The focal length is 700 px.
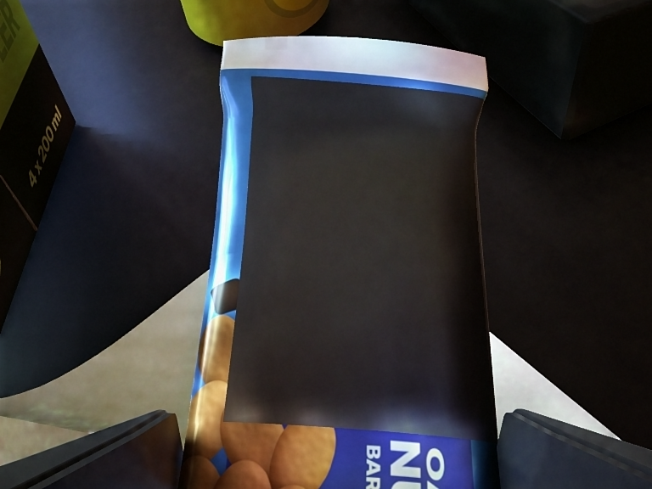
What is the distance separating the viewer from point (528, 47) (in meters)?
0.220

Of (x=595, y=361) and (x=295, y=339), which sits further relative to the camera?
(x=595, y=361)

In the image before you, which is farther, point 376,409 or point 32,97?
point 32,97

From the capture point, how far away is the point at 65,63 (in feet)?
0.900

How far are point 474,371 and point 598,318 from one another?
92 mm

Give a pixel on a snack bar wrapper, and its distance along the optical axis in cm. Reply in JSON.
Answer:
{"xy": [339, 384], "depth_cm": 9.9}

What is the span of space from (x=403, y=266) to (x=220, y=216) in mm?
31

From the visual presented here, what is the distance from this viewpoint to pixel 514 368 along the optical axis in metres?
0.173

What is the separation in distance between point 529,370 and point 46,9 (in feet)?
0.822

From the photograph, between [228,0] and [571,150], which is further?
[228,0]

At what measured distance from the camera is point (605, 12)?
0.200 m

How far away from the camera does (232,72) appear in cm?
13.1

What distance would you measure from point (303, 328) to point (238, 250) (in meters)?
0.016

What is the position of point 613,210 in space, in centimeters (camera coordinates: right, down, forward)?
(8.3, -1.0, 20.2)

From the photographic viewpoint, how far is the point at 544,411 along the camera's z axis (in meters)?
0.165

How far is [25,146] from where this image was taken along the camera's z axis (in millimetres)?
215

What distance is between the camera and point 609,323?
0.589 feet

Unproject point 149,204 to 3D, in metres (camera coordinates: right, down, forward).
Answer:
(-0.056, -0.013, 0.223)
